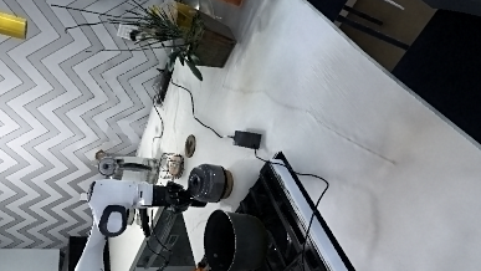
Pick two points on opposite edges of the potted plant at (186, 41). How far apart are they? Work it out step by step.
Physical span ≈ 44.2 cm
Endpoints: (107, 19), (230, 54)
Span in the image = √((230 − 107)² + (54 − 19)²) = 128 px
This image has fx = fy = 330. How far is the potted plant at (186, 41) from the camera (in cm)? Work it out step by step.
Distance = focal length × physical span / span in the image = 330 × 44.2 / 128 = 114.0 cm
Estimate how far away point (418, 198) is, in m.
0.554
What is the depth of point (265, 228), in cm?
86.5
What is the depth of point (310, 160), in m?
0.788
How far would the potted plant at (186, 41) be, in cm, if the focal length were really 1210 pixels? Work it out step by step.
Distance = focal length × physical span / span in the image = 1210 × 44.2 / 128 = 417.8 cm
